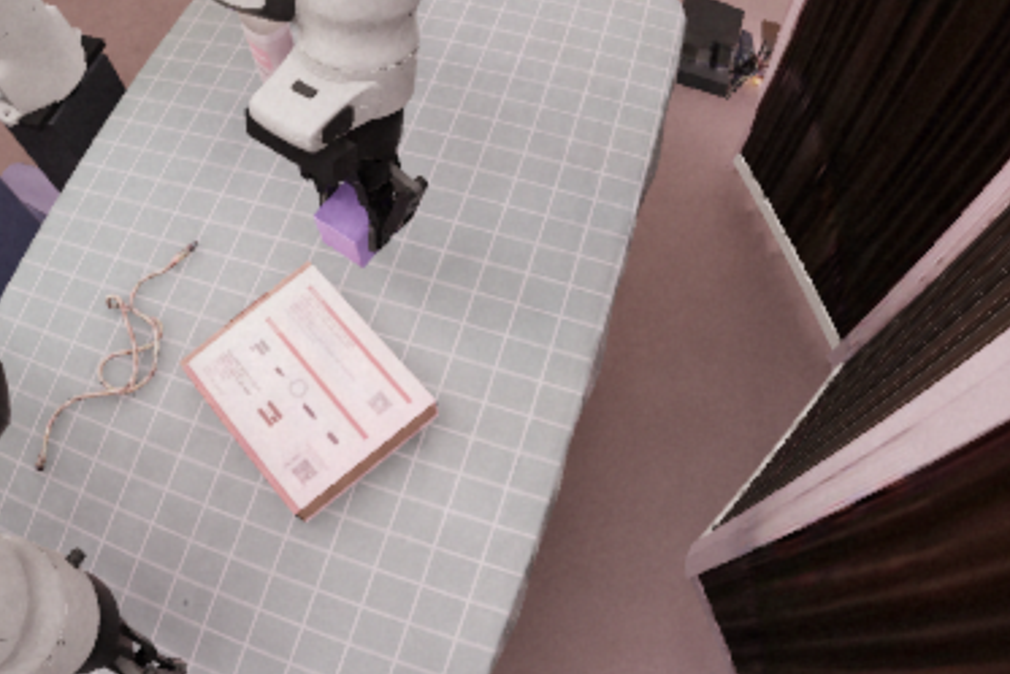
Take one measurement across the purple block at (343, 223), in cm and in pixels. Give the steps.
True span ≈ 7.3 cm
Edges: (330, 197), (365, 267)
Apparent span = √((365 − 330)² + (267 − 197)²) = 78 px
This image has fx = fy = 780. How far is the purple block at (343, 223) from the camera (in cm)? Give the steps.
Distance = focal length × true span / apparent span = 780 × 7.3 / 78 = 73.0 cm
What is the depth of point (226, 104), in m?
0.964
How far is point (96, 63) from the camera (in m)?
1.022
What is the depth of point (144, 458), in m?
0.793
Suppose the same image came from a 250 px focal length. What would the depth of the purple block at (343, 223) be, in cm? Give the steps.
Distance = focal length × true span / apparent span = 250 × 7.3 / 78 = 23.4 cm
